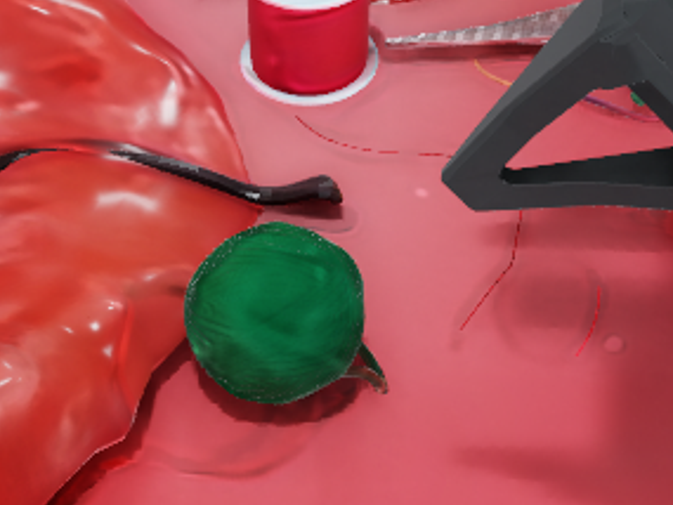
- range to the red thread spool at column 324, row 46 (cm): 65
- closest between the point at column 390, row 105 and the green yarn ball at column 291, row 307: green yarn ball at column 291, row 307
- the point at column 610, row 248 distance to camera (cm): 62
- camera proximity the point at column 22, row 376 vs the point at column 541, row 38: point at column 22, row 376
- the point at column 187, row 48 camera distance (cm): 69
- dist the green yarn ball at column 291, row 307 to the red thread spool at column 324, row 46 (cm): 14
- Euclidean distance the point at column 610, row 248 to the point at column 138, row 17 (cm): 20
